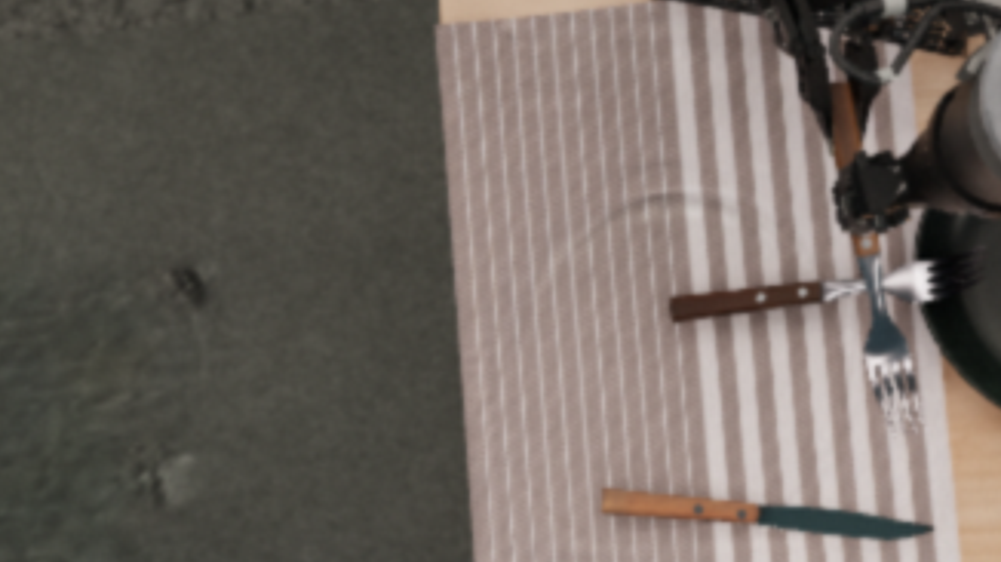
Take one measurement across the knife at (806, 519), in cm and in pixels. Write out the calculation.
True size ≈ 20.2 cm
Edges: (602, 500), (928, 531)
Size in pixels = √((928 − 602)² + (531 − 500)²) = 327 px
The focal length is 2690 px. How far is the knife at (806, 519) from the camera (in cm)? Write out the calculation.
Distance = focal length × true size / size in pixels = 2690 × 20.2 / 327 = 166.2 cm
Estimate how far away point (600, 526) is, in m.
1.680
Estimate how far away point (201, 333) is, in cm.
235.6
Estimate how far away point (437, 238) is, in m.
2.345
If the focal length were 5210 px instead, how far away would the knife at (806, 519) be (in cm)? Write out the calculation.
Distance = focal length × true size / size in pixels = 5210 × 20.2 / 327 = 321.8 cm
